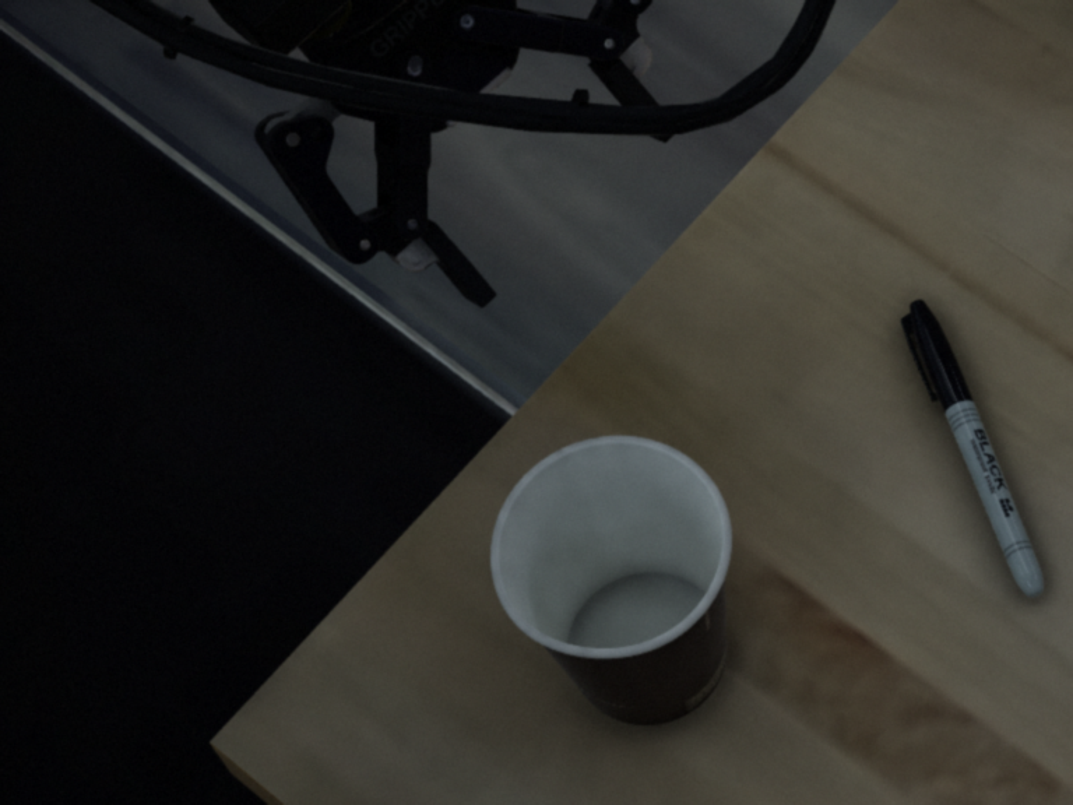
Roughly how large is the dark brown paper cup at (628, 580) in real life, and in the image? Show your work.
Physical span ≈ 8.6 cm
Edges: (491, 573), (724, 585)
Apparent span = √((724 - 491)² + (585 - 573)²) = 233 px
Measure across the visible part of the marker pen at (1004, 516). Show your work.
Physical span ≈ 8.7 cm
Edges: (957, 402), (1037, 595)
Apparent span = √((1037 - 957)² + (595 - 402)²) = 209 px
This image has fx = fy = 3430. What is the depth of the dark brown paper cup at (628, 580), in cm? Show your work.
Depth = focal length · physical span / apparent span = 3430 · 8.6 / 233 = 126.6 cm
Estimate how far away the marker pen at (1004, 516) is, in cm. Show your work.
Depth = focal length · physical span / apparent span = 3430 · 8.7 / 209 = 142.8 cm
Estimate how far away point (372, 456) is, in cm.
238.6
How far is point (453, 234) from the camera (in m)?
2.456
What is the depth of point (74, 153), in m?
2.527
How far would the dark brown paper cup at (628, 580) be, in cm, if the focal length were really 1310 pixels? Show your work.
Depth = focal length · physical span / apparent span = 1310 · 8.6 / 233 = 48.4 cm
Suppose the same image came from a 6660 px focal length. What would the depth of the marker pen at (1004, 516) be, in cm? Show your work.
Depth = focal length · physical span / apparent span = 6660 · 8.7 / 209 = 277.2 cm
